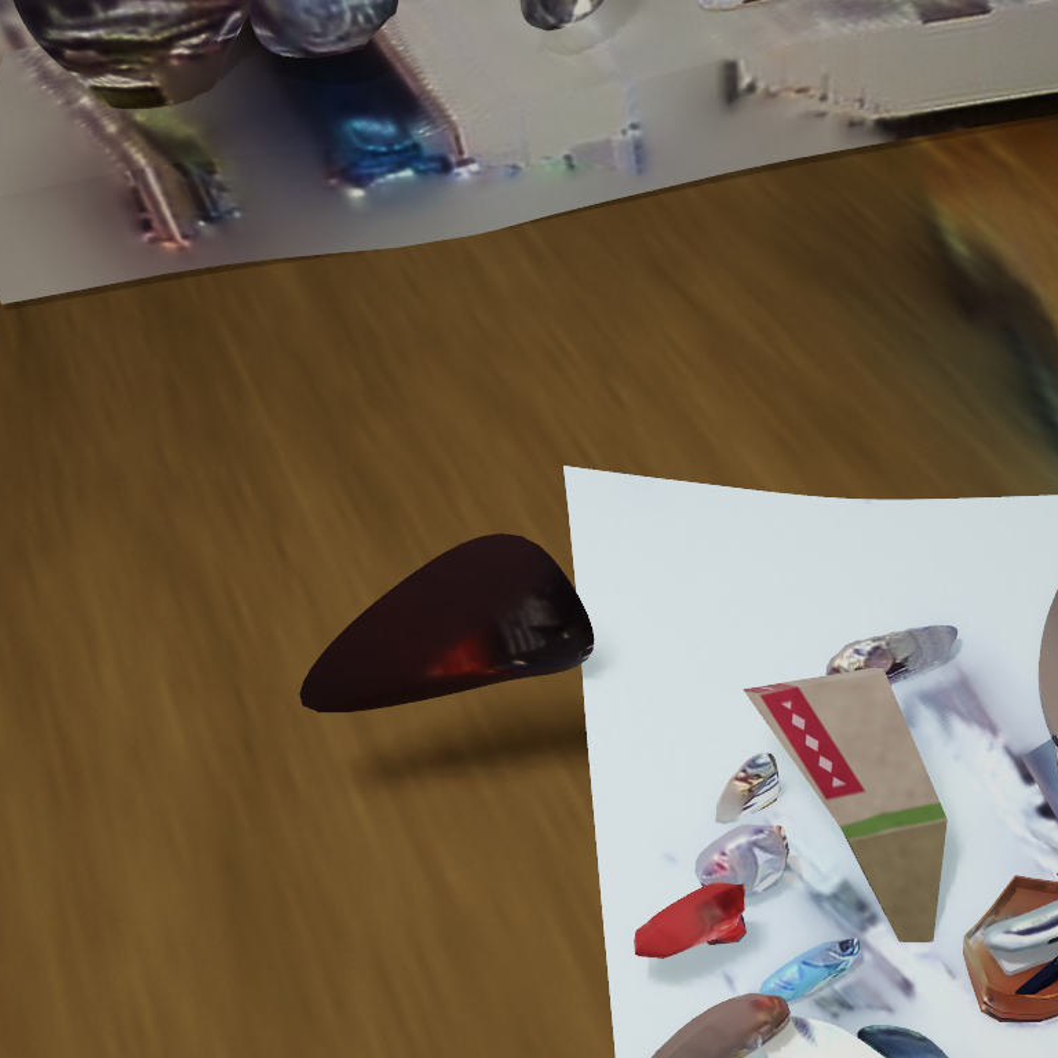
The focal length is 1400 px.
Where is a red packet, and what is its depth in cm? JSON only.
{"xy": [714, 926], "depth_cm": 162.1}
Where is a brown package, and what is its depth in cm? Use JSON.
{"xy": [891, 828], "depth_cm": 169.1}
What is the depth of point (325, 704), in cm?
203.1
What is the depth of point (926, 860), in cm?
168.7
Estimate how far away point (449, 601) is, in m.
1.84
